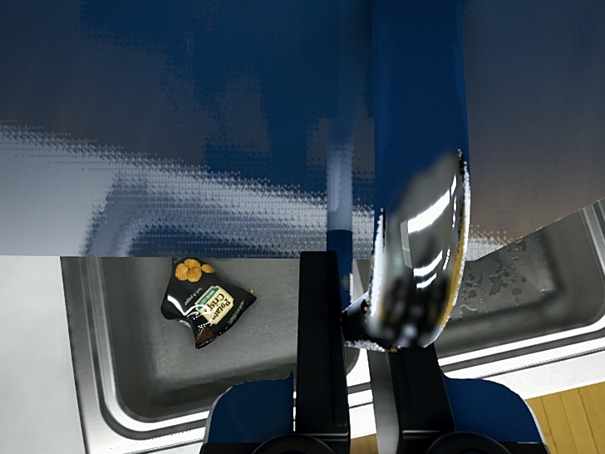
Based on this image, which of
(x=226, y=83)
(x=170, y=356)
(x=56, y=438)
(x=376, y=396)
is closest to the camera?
(x=226, y=83)

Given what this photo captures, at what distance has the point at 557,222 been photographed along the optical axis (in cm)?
85.4

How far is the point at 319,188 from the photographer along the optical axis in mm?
102

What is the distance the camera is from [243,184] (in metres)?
0.100

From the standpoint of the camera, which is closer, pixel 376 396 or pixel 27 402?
pixel 376 396

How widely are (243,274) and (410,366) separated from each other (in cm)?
83.3

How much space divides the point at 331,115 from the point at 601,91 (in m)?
0.033

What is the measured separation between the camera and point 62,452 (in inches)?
28.09

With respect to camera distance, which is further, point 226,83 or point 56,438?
point 56,438

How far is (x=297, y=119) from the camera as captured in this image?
0.070 m

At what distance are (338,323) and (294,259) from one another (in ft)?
2.687

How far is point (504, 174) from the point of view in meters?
0.092

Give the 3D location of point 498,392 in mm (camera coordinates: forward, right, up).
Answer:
(72, 27, -23)

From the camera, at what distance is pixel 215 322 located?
0.836 metres

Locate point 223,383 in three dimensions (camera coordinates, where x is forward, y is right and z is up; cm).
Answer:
(84.5, -12.8, -25.6)

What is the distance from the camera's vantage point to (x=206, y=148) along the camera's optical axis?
82 mm

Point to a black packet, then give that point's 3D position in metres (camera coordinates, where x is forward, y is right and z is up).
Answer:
(204, 298), at (0.833, -0.159, -0.114)
